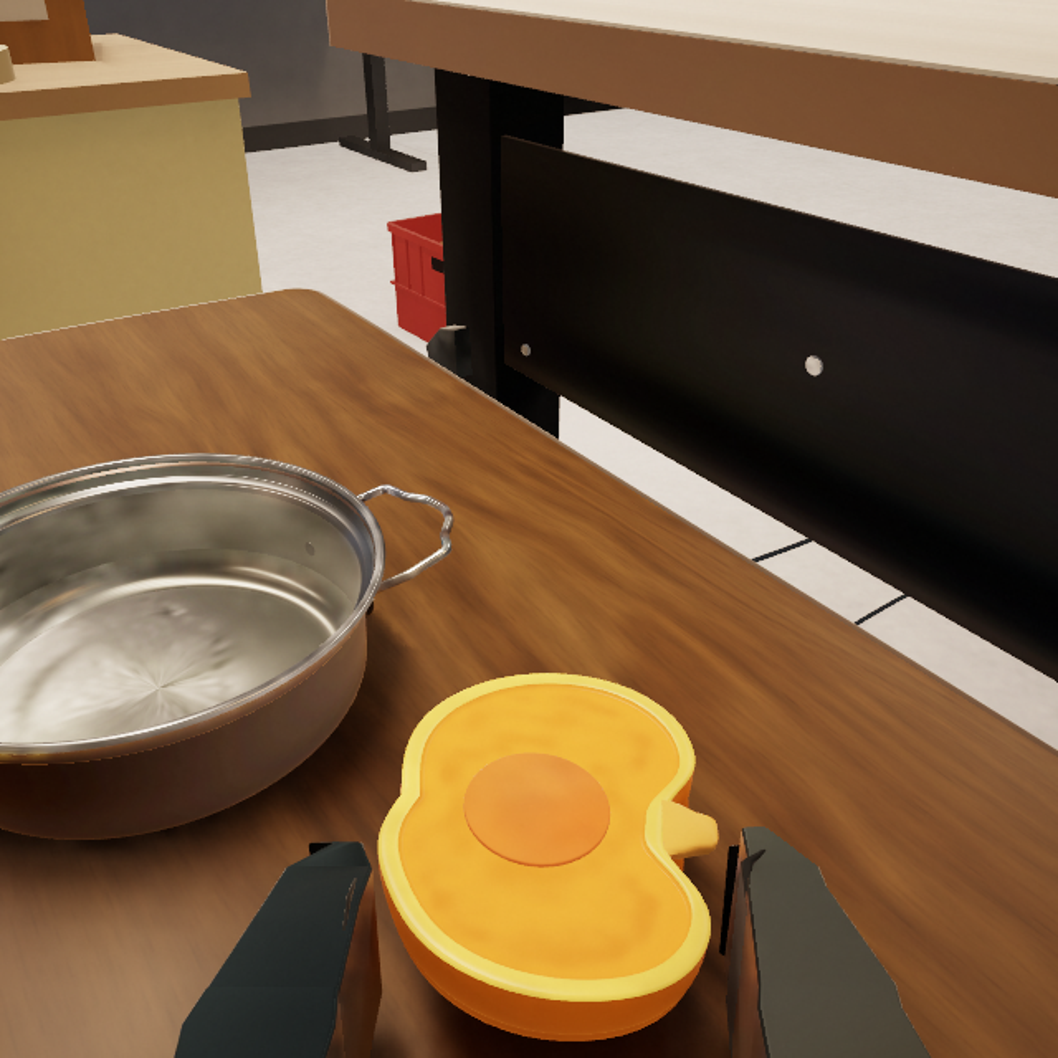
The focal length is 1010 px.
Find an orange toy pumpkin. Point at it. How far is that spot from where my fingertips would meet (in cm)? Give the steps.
Where the fingertips would meet: at (551, 905), depth ≈ 14.2 cm
Orange toy pumpkin: at (576, 939), depth ≈ 12.8 cm
Ahead = object depth − fingertip depth = 12.8 − 14.2 = -1.4 cm
Right of the fingertips ≈ 0.3 cm
Down from the fingertips ≈ -0.1 cm
Distance = √(ahead² + right² + down²) = √((-1.4)² + 0.3² + (-0.1)²) = 1.4 cm
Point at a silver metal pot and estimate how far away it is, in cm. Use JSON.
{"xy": [228, 681], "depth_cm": 21.1}
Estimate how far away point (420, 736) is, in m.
0.156
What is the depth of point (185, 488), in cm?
23.5
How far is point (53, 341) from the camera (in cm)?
38.3
